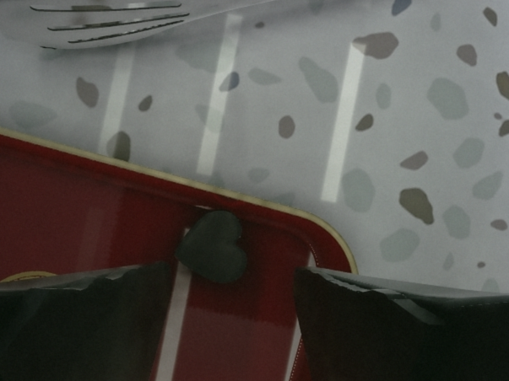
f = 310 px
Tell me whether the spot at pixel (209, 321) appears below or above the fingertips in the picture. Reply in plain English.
In the picture, the spot at pixel (209, 321) is below the fingertips.

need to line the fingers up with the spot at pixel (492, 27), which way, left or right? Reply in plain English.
In this image, the spot at pixel (492, 27) sits on the gripper's right.

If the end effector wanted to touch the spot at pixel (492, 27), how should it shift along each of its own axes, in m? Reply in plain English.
The TCP reaches the spot at pixel (492, 27) after a tool-frame translation of 0.118 meters right, 0.062 meters up and 0.083 meters forward.

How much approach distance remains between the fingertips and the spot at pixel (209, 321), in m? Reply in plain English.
Measured along the approach axis, the fingertips are short of the spot at pixel (209, 321) by 0.012 meters.

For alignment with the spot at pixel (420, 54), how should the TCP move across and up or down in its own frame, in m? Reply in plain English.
Aligning the claw with the spot at pixel (420, 54) in the gripper frame takes 0.085 meters right and 0.052 meters up.

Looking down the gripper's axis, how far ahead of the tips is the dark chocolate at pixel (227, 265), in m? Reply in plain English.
To be level with the dark chocolate at pixel (227, 265), the gripper must still advance 0.015 meters.

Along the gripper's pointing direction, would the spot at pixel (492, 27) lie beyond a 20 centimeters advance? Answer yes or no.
No.

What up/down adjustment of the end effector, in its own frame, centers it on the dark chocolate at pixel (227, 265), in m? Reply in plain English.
The gripper's vertical error to the dark chocolate at pixel (227, 265), expressed in its own frame, is 0.017 meters down.

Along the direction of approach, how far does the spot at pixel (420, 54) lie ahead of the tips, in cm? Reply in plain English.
The forward offset of the spot at pixel (420, 54) from the gripper's fingertips along the gripper's axis is 7.6 centimeters.

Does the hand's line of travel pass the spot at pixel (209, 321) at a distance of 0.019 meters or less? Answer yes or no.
No.

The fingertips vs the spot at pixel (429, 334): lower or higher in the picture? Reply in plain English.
In the picture, the fingertips appear higher than the spot at pixel (429, 334).

